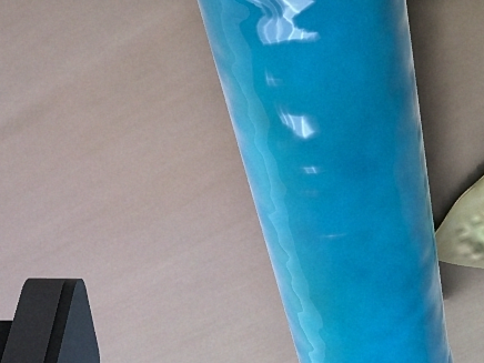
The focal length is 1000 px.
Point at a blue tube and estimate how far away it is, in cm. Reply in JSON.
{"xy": [349, 250], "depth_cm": 24.5}
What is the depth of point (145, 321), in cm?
32.8
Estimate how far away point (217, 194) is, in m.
0.291
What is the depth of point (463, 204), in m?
0.286
